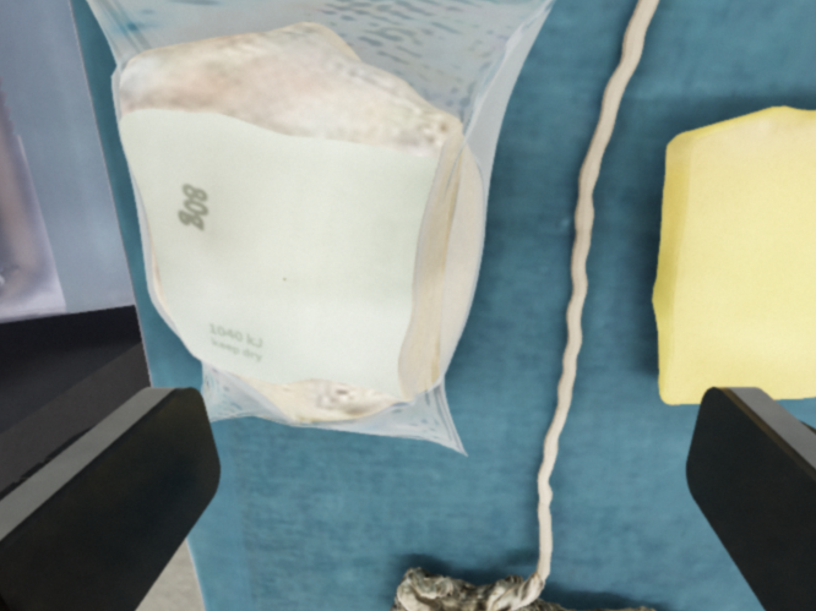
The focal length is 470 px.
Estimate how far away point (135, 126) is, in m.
0.108
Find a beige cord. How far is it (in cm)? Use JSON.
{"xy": [550, 445], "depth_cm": 20.1}
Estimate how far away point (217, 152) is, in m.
0.110
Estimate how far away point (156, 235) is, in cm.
12.0
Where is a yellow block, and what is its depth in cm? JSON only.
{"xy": [750, 187], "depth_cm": 13.5}
